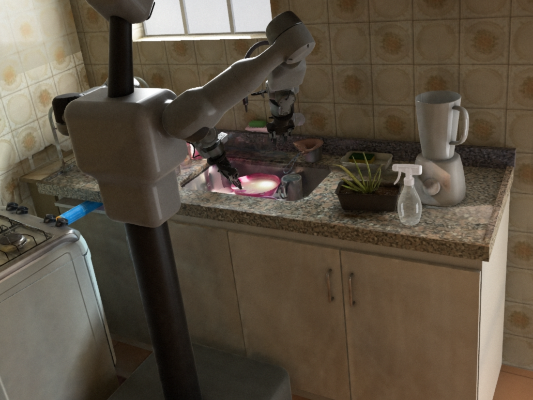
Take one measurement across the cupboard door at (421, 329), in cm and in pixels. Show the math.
Real span ≈ 43.0 cm
Opposite edges: (346, 329), (479, 329)
Span in the image = 479 - 346 = 133 px
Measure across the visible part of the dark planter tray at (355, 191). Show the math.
Real span ≈ 18.6 cm
Opposite edges: (342, 180), (401, 183)
Span in the image = sqrt((401 - 342)^2 + (183 - 180)^2) = 59 px
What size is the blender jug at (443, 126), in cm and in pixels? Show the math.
Real span ≈ 21.6 cm
Opposite edges: (439, 90), (447, 159)
Span in the image = sqrt((447 - 439)^2 + (159 - 90)^2) = 69 px
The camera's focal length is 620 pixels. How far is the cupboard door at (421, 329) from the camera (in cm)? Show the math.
Depth = focal length * real span / span in the image = 620 * 43.0 / 133 = 200.5 cm
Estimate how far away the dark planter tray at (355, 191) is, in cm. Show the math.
Depth = focal length * real span / span in the image = 620 * 18.6 / 59 = 195.5 cm
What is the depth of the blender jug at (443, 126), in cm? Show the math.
Depth = focal length * real span / span in the image = 620 * 21.6 / 69 = 194.1 cm
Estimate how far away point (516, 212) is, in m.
2.179
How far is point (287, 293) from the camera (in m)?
2.180
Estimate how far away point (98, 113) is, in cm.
167.4
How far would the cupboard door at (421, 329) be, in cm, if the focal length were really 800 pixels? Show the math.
Depth = focal length * real span / span in the image = 800 * 43.0 / 133 = 258.6 cm
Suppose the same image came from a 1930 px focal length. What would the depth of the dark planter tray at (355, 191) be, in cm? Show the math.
Depth = focal length * real span / span in the image = 1930 * 18.6 / 59 = 608.4 cm
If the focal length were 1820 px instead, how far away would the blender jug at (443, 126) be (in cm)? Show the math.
Depth = focal length * real span / span in the image = 1820 * 21.6 / 69 = 569.7 cm
